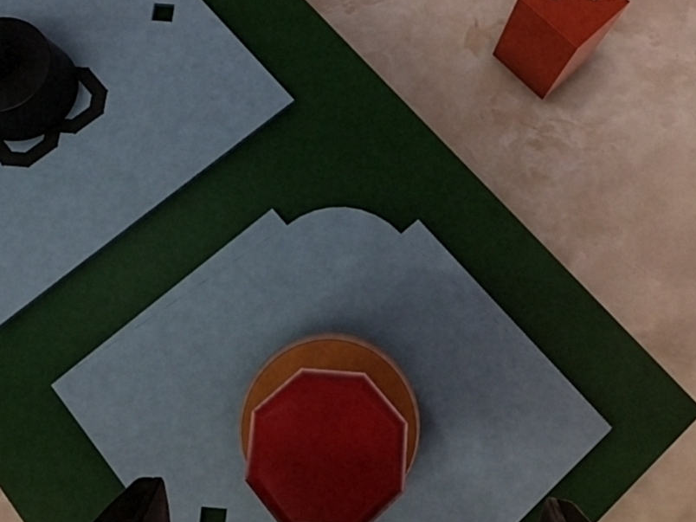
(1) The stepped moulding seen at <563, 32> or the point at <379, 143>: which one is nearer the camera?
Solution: That would be the point at <379, 143>.
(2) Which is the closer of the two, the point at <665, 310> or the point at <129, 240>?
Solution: The point at <129, 240>.
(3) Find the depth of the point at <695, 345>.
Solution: It's about 331 millimeters away.
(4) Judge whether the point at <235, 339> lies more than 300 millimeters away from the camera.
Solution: No.
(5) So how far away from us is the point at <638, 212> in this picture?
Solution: Looks like 347 millimeters.
